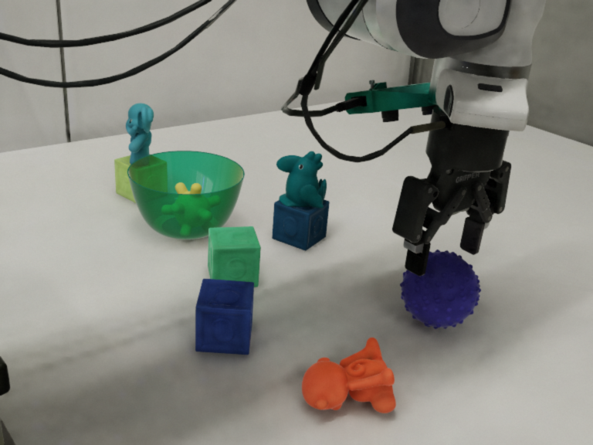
Question: Of the purple round toy located at <448, 287> and the teal toy bird located at <299, 175>, which has the smaller depth?
Answer: The purple round toy.

Question: Compute the norm of the vector from the teal toy bird located at <299, 175> to the green bowl located at <157, 178>.
Answer: 0.21 m.

Question: depth from camera for the dark blue block located at <306, 235>
Answer: 0.87 m.

Question: Checking: how far is the orange toy located at <369, 375> from my camera right now?
Answer: 0.60 m.

